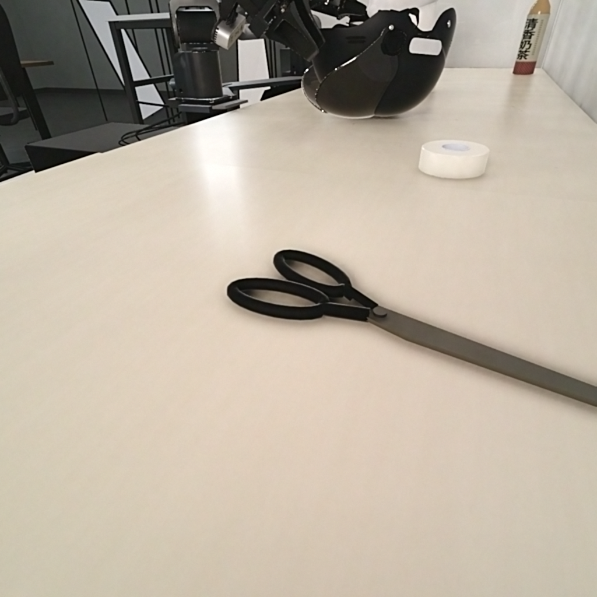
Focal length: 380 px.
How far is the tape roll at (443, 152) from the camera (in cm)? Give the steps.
Actual size ≈ 7.2 cm
Edge pixels: (420, 156), (486, 162)
Size in pixels = sqrt((486 - 420)^2 + (162 - 156)^2) = 66 px
Distance = focal length * actual size / size in pixels = 380 * 7.2 / 66 = 41.5 cm
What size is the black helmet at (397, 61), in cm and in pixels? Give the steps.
Actual size ≈ 25.9 cm
Edge pixels: (309, 67), (445, 58)
Size in pixels = sqrt((445 - 309)^2 + (67 - 58)^2) = 136 px
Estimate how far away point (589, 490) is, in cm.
13.7
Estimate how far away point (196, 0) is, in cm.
70.6
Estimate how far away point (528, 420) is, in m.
0.16
